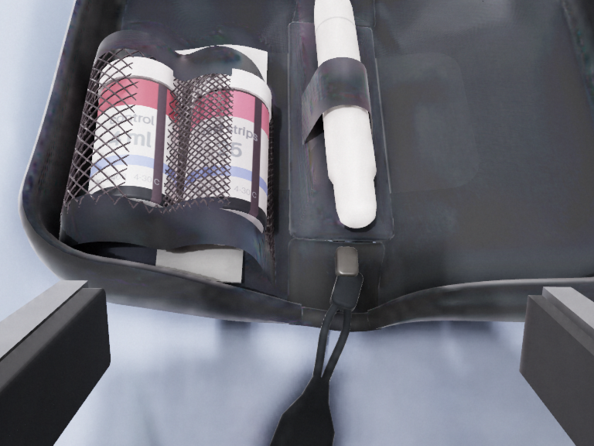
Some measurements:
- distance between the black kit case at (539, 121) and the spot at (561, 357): 14.8 centimeters
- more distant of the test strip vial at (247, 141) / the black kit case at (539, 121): the black kit case
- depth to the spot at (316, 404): 14.8 centimeters
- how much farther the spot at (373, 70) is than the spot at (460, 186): 2.8 centimeters
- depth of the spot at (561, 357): 6.8 centimeters
